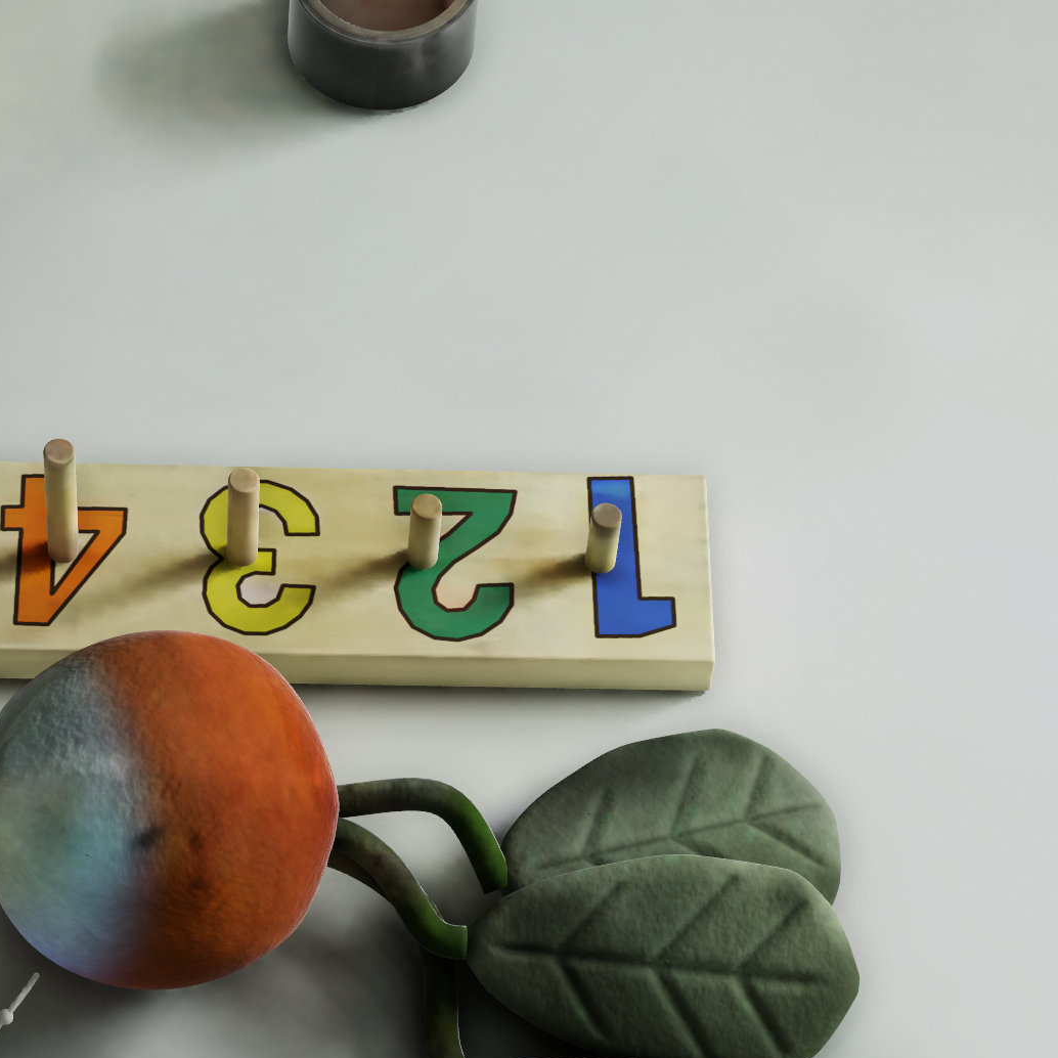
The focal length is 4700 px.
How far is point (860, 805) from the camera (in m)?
1.050
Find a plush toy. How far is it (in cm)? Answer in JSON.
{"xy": [176, 779], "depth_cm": 96.3}
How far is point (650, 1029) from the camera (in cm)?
100.5
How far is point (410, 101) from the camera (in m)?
1.148
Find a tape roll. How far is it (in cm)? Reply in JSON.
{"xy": [318, 42], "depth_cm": 113.6}
